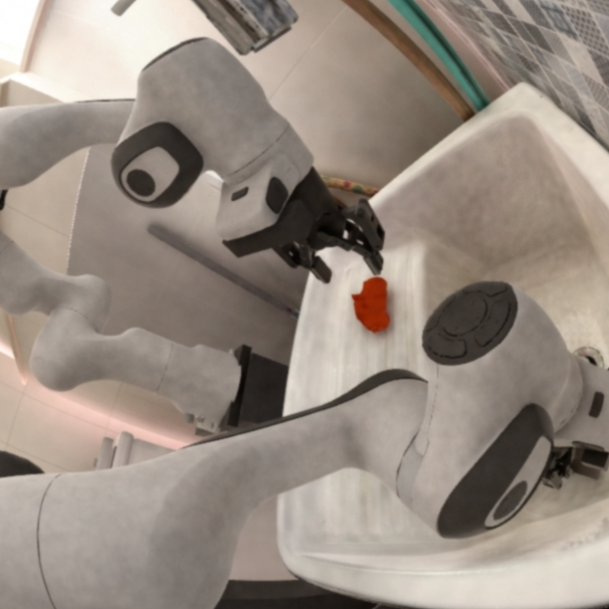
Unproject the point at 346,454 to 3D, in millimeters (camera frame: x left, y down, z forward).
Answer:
(-35, 128, 260)

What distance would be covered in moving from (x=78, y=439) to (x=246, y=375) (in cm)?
160.6

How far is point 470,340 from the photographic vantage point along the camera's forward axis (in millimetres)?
171

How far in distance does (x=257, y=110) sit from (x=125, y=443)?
132.6 cm

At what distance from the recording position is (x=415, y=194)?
44.9 cm

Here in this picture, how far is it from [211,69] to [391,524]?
0.469 m

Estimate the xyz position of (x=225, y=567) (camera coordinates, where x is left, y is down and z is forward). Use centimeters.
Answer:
(4.5, 14.7, 14.0)

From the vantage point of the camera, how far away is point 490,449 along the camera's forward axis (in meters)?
0.160

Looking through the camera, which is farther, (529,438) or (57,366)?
(57,366)

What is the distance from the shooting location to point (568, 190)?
12.60 inches

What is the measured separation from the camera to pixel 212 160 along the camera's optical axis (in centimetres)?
27.4

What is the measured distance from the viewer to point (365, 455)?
24.8 centimetres

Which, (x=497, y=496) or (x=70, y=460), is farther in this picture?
(x=70, y=460)

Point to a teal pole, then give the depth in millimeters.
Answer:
(416, 14), 241 millimeters

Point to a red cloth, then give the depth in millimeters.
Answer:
(373, 292), 473 millimeters

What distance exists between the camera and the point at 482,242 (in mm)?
483

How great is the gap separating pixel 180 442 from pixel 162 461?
6.538ft

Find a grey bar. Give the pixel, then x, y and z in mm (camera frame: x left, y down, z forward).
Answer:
(121,7), at (87, -140, 93)

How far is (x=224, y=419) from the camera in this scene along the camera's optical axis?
585mm

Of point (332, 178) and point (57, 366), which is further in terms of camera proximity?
point (332, 178)
